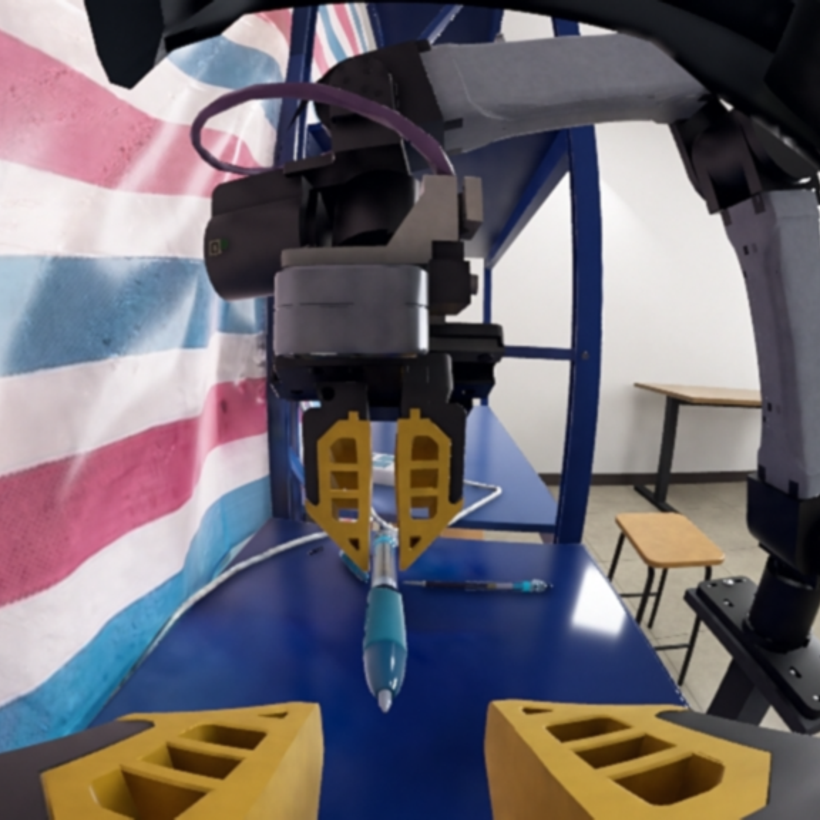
How far does the arm still need to advance before the fingertips are even with the teal pen grip at <379, 617> in mm?
=> roughly 41 mm
In camera terms, does the TCP go up or down to point at pixel <451, 405>?
=> up
From the fingertips, how far forward (along the gripper axis) is the white cable at <151, 645> in mm?
=> roughly 221 mm
